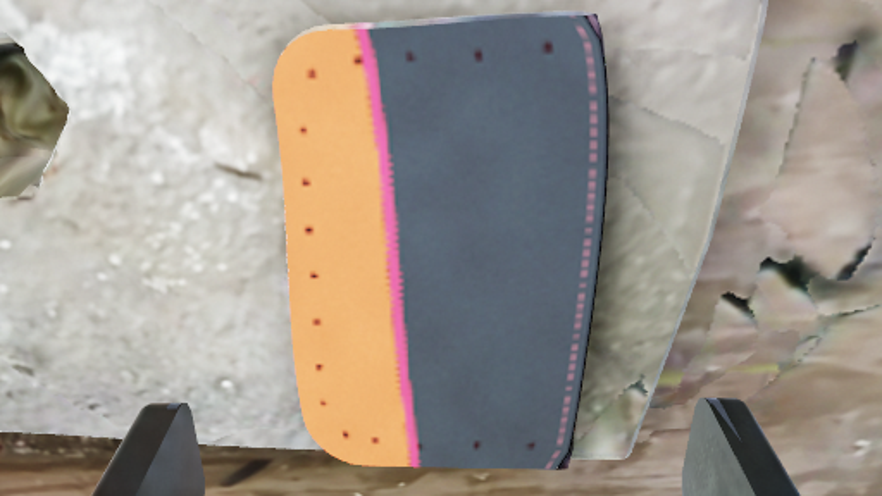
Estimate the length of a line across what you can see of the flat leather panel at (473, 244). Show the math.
Real size: about 7.1 cm
Edge pixels: (288, 253), (602, 238)
Size in pixels = sqrt((602 - 288)^2 + (253 - 238)^2) = 314 px
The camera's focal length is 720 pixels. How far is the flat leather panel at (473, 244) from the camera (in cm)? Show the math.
Depth = focal length * real size / size in pixels = 720 * 7.1 / 314 = 16.3 cm
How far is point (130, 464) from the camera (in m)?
0.098
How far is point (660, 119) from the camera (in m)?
0.153
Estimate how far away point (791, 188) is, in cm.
18.9
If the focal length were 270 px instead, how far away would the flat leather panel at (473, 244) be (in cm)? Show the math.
Depth = focal length * real size / size in pixels = 270 * 7.1 / 314 = 6.1 cm
